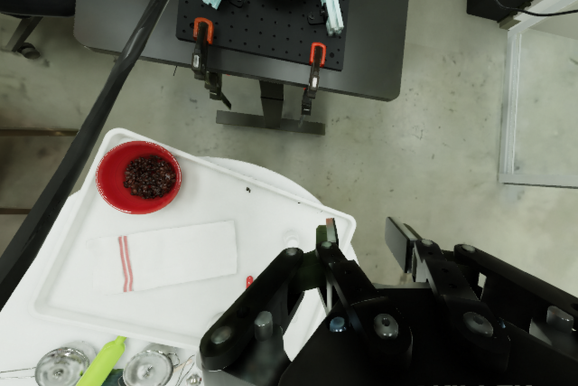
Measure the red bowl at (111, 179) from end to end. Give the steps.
Real size: about 16.2 cm
Endpoints: (138, 141), (138, 214)
Size in the image = 214 - 141 = 73 px
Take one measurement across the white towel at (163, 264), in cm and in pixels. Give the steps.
Real size: about 14.1 cm
Endpoints: (159, 229), (166, 285)
Size in the image = sqrt((166 - 159)^2 + (285 - 229)^2) = 56 px
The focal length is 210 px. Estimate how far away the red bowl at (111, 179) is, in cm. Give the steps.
Distance from the camera = focal length * real size / size in the image = 210 * 16.2 / 73 = 46.6 cm
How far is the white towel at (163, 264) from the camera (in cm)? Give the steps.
Distance from the camera = focal length * real size / size in the image = 210 * 14.1 / 56 = 52.9 cm
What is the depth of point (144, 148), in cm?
48.8
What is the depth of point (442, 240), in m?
1.545
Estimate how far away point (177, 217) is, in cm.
53.6
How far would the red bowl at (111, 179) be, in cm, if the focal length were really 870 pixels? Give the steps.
Distance from the camera = focal length * real size / size in the image = 870 * 16.2 / 73 = 193.1 cm
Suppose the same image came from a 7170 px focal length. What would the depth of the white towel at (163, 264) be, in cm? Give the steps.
Distance from the camera = focal length * real size / size in the image = 7170 * 14.1 / 56 = 1805.3 cm
